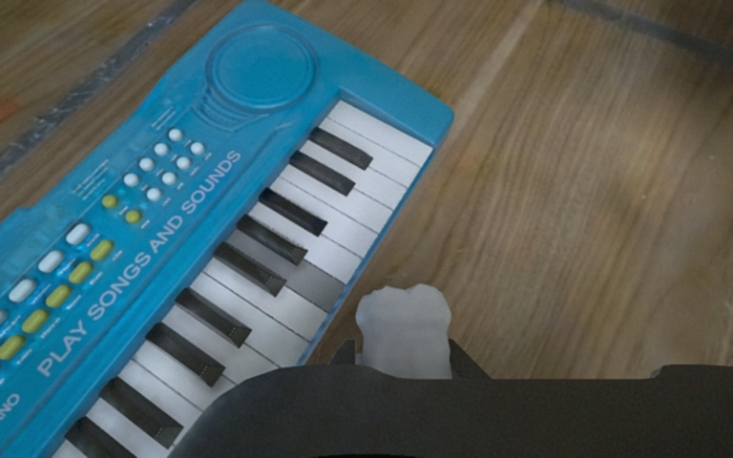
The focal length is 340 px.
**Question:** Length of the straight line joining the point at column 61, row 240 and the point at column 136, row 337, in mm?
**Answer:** 62 millimetres

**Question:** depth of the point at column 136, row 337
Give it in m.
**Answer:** 0.156 metres

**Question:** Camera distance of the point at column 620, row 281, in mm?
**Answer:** 211 millimetres

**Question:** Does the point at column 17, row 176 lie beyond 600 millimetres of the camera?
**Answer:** no

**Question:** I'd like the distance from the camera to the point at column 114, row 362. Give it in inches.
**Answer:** 6.0 inches

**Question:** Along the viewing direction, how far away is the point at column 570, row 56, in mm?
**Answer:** 280 millimetres

